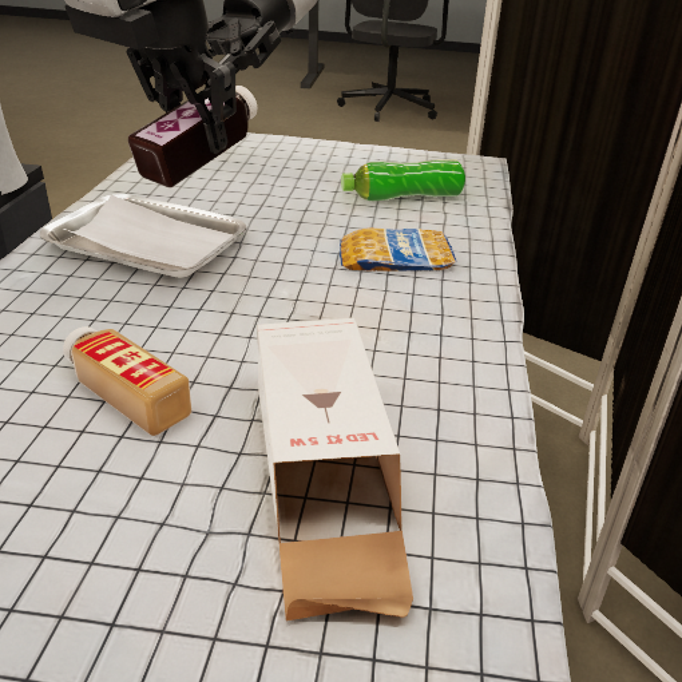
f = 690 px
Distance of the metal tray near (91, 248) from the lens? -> ~0.994 m
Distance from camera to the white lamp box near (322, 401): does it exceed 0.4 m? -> yes
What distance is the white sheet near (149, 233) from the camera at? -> ~1.032 m
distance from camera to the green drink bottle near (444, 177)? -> ~1.170 m
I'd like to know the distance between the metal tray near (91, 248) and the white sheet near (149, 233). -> ~0.084 m
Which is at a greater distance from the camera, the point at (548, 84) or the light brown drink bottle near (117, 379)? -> the point at (548, 84)
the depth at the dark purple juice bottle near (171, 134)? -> ~0.719 m
